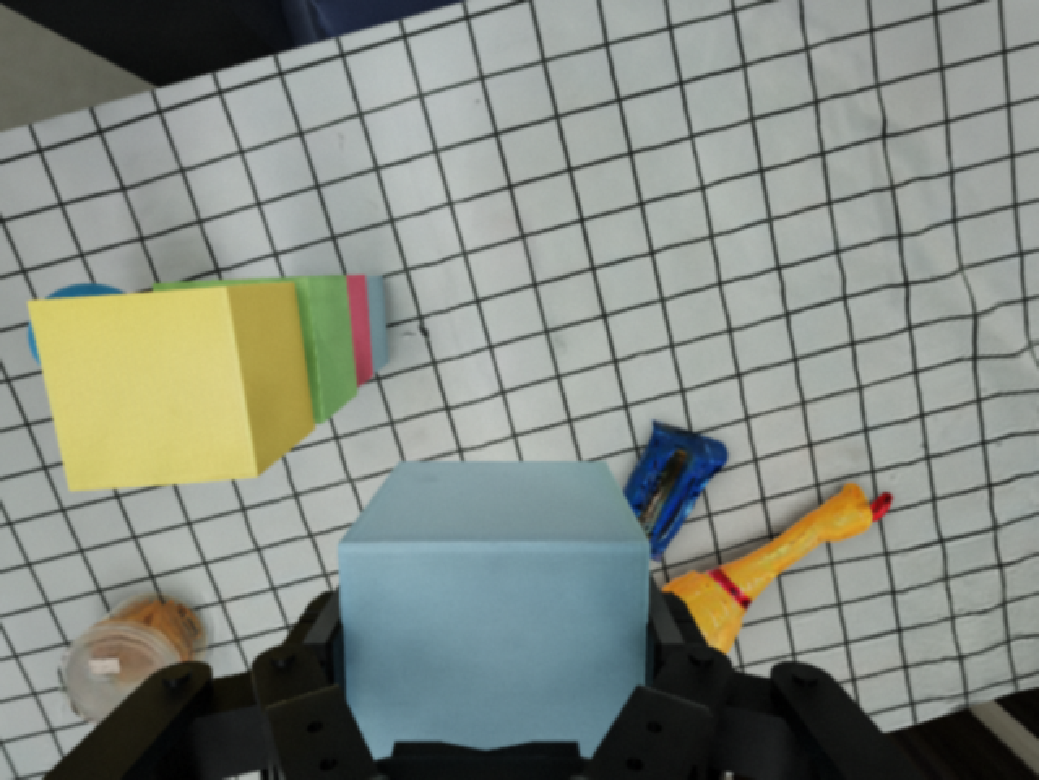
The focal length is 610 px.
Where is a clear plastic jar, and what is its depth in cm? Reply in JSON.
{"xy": [172, 619], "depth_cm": 50.6}
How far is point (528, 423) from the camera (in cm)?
51.0
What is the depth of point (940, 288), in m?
0.49
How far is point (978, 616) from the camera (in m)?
0.55
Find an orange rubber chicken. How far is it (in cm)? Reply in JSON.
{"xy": [724, 590], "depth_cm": 49.5}
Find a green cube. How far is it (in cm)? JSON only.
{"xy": [325, 361], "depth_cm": 30.2}
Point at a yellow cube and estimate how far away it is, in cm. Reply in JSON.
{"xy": [146, 369], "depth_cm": 21.8}
